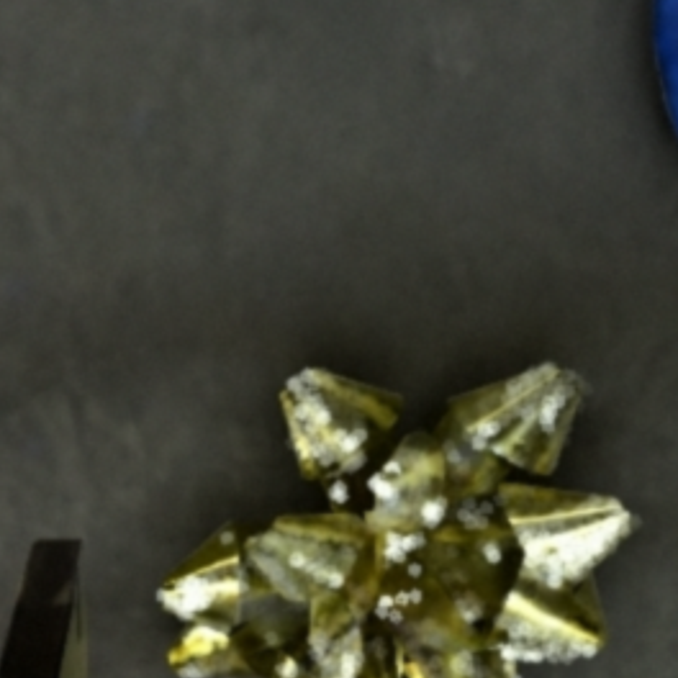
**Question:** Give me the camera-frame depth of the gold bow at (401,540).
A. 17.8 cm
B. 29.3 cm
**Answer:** A. 17.8 cm

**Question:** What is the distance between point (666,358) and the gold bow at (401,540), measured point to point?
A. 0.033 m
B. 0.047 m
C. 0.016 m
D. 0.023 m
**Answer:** B. 0.047 m

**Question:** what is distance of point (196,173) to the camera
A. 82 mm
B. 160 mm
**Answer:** B. 160 mm

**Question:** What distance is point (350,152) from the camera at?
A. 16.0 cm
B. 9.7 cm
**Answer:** A. 16.0 cm

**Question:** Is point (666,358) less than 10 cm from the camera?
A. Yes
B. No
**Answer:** B. No

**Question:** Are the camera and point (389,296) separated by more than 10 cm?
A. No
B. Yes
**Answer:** B. Yes

